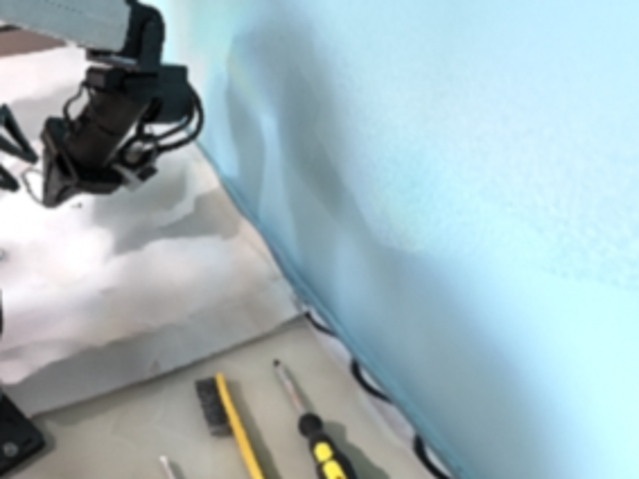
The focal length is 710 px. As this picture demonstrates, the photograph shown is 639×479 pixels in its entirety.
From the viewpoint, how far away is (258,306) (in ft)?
2.695

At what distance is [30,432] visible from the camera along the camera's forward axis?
0.669 m

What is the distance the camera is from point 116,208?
102.5cm

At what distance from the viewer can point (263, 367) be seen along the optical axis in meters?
0.750

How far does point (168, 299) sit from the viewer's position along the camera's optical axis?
0.854m

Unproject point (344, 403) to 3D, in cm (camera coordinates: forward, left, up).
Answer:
(70.5, -2.4, -16.5)

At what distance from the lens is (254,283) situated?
854 mm

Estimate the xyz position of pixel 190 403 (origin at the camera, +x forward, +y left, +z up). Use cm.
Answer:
(71.6, 13.4, -17.2)

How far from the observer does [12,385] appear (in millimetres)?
736

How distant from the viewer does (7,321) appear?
828 mm

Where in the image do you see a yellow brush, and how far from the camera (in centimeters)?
(215, 412), 68.3 centimeters
